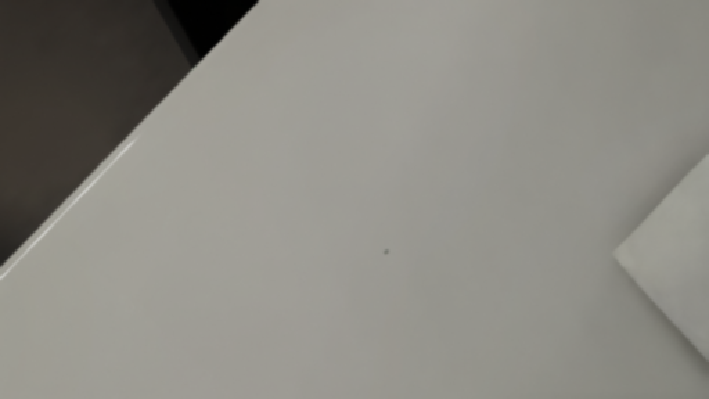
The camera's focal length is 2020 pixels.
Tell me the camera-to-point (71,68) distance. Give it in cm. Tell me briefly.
The depth is 156.8 centimetres.
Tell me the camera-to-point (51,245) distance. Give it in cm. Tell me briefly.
The depth is 57.2 centimetres.
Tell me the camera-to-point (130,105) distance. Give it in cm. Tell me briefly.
The depth is 154.8 centimetres.
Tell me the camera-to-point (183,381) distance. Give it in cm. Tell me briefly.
The depth is 55.1 centimetres.
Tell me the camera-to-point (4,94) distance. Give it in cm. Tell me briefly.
The depth is 157.0 centimetres.
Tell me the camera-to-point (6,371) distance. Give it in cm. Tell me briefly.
The depth is 56.1 centimetres.
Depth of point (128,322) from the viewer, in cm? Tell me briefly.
56.0 centimetres.
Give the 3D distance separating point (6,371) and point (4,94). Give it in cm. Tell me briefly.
It comes to 103.2 centimetres.
